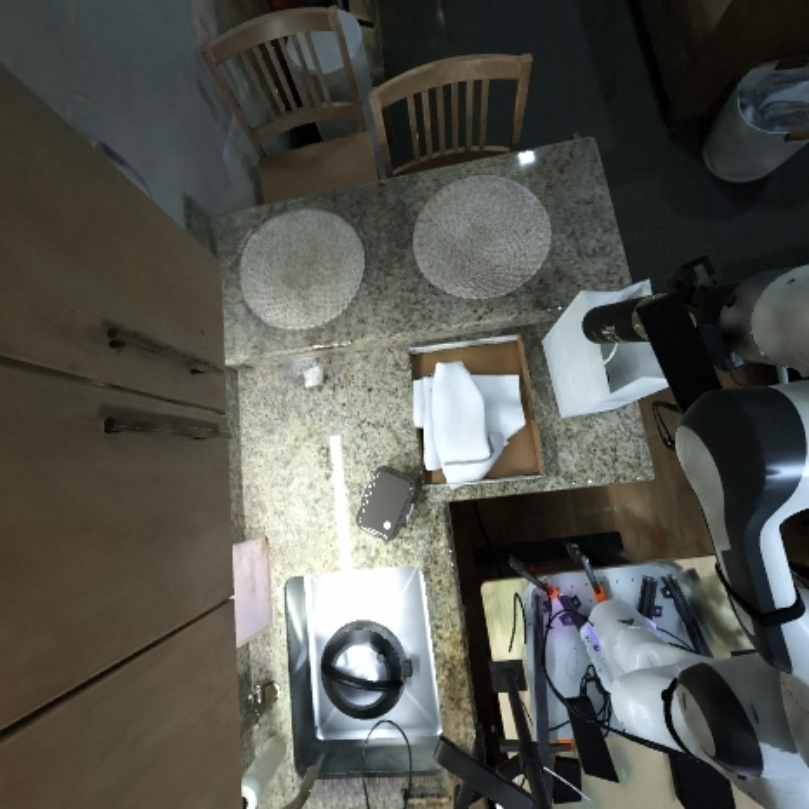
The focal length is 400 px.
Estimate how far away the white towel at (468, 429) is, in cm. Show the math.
True size ≈ 31.0 cm
Opposite edges: (462, 364), (473, 480)
Size in pixels = sqrt((473 - 462)^2 + (480 - 364)^2) = 117 px
Distance = focal length * true size / size in pixels = 400 * 31.0 / 117 = 106.0 cm
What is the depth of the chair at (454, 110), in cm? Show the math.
True size ≈ 46.0 cm
Opposite edges: (375, 127), (525, 95)
Size in pixels = sqrt((525 - 375)^2 + (127 - 95)^2) = 153 px
Distance = focal length * true size / size in pixels = 400 * 46.0 / 153 = 120.3 cm
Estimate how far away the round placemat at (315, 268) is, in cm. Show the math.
True size ≈ 39.2 cm
Opposite edges: (238, 268), (364, 268)
Size in pixels = 364 - 238 = 126 px
Distance = focal length * true size / size in pixels = 400 * 39.2 / 126 = 124.4 cm
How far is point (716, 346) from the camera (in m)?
0.40
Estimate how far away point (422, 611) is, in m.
1.23
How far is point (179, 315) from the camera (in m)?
0.56
